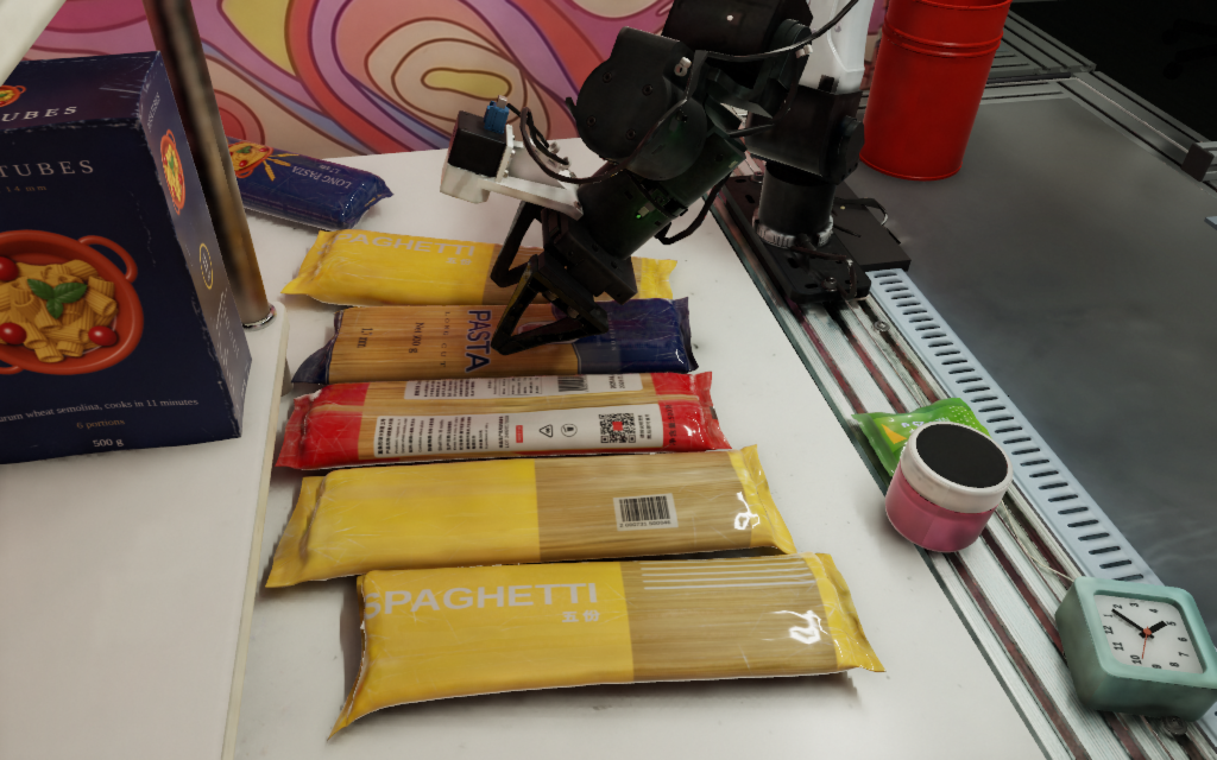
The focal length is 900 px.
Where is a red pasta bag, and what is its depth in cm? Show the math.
Position in the image: (611, 401)
Endpoints: (285, 428), (715, 408)
Span in the image = √((715 - 285)² + (428 - 408)²) = 430 px
Physical span ≈ 28.7 cm
Distance from the camera = focal length × physical span / span in the image = 900 × 28.7 / 430 = 60.1 cm
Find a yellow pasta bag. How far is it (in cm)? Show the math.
Position in the image: (478, 523)
Endpoints: (285, 529), (772, 498)
Span in the image = √((772 - 285)² + (529 - 498)²) = 488 px
Physical span ≈ 29.3 cm
Distance from the camera = focal length × physical span / span in the image = 900 × 29.3 / 488 = 54.0 cm
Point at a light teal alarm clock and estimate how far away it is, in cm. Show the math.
Position in the image: (1114, 652)
Endpoints: (1128, 713), (1144, 584)
Span in the image = √((1144 - 1128)² + (713 - 584)²) = 130 px
Physical span ≈ 7.1 cm
Distance from the camera = focal length × physical span / span in the image = 900 × 7.1 / 130 = 49.2 cm
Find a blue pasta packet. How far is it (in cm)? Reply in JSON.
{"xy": [301, 179], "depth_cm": 80.9}
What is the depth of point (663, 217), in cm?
58.0
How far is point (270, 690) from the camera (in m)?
0.472
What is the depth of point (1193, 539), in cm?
57.1
